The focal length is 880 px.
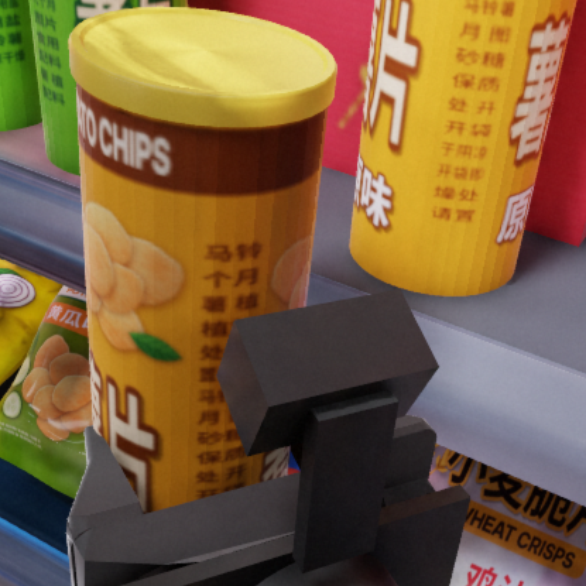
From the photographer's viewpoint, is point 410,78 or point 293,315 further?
point 410,78

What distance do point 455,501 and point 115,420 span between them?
111 millimetres

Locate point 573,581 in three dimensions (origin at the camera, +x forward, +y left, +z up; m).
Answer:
(0.442, -0.144, -0.148)

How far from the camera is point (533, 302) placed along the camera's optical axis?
354mm

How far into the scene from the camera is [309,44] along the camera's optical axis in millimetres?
267

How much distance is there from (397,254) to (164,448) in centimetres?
12.5

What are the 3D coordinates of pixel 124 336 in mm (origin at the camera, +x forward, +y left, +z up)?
(265, 50, -13)

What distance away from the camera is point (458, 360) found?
1.089 ft

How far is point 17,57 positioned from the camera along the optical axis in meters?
0.45

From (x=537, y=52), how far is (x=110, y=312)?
0.17 meters

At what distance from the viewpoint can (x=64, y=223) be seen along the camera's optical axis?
413mm

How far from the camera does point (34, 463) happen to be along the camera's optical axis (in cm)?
63.1

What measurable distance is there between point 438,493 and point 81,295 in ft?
1.48

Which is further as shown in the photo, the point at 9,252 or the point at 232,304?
the point at 9,252

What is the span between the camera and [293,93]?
0.23 m

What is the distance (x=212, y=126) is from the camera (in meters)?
0.23

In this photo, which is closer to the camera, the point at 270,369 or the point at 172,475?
the point at 270,369
